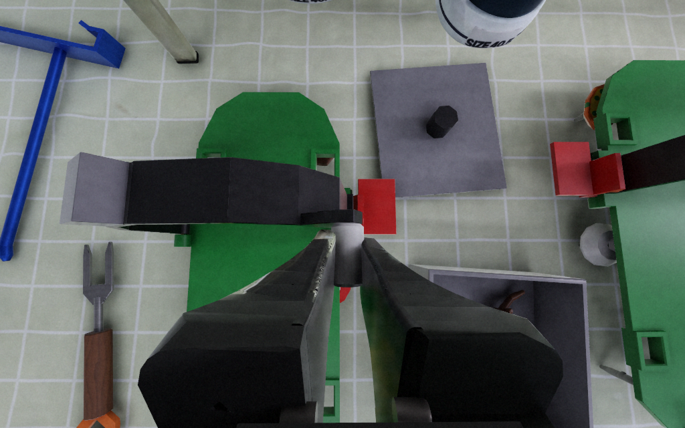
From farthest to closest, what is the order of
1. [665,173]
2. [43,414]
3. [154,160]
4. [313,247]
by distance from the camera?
[43,414] > [665,173] > [154,160] > [313,247]

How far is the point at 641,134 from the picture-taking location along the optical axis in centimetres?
20.4

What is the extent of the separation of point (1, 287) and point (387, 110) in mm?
376

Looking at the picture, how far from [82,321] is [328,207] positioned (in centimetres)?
25.8

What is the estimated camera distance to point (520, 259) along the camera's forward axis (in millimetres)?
236

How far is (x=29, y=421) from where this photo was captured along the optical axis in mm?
214

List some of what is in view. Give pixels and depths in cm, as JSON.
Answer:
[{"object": "white toadstool", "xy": [606, 257], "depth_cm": 20.8}, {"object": "fork", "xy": [101, 358], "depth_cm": 20.8}, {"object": "silver metal shoe rack", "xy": [176, 50], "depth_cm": 23.5}, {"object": "box lid", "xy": [411, 106], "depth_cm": 24.3}]

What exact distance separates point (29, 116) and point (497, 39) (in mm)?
408

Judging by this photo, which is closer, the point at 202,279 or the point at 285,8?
the point at 202,279

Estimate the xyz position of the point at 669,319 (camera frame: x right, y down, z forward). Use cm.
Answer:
(23.5, 7.6, 18.7)

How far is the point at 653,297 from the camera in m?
0.189

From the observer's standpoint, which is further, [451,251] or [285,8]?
[285,8]

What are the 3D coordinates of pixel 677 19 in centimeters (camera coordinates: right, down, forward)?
(34.8, -20.1, 27.0)

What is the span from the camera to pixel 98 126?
9.71 inches

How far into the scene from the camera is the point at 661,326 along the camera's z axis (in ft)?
0.611

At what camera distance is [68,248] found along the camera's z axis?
0.762ft

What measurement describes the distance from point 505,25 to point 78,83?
1.211 ft

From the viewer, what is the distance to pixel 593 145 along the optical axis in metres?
0.251
